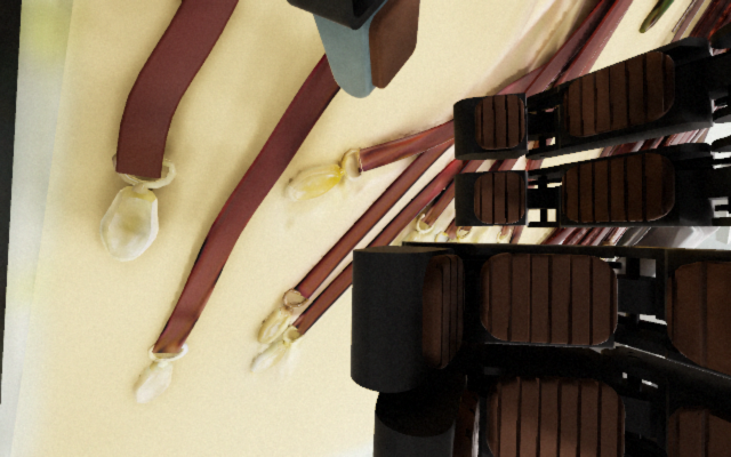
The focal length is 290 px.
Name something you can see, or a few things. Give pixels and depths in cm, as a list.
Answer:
- green handled pliers [650,23]: 27.6 cm
- long maroon strap [199,22]: 12.3 cm

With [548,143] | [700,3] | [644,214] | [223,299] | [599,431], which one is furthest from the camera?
[700,3]

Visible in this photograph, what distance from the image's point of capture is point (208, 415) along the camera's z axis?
254 millimetres

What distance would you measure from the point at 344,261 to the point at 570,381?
19.3 cm

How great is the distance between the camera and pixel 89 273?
0.504ft

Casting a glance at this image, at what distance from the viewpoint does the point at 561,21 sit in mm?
229

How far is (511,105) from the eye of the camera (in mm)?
98

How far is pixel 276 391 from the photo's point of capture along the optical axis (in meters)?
0.285

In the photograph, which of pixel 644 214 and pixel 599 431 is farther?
pixel 644 214

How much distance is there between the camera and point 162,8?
119 mm

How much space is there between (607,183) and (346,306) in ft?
0.739

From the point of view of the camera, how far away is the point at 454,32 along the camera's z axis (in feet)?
0.617

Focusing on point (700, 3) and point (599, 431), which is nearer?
point (599, 431)

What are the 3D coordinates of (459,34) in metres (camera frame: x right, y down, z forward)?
(0.061, -0.125, 0.191)

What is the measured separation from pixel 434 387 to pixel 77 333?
210 mm

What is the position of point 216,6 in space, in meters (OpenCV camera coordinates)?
(-0.062, -0.093, 0.123)

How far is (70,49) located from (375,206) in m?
0.172

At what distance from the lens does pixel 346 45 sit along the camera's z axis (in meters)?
0.070
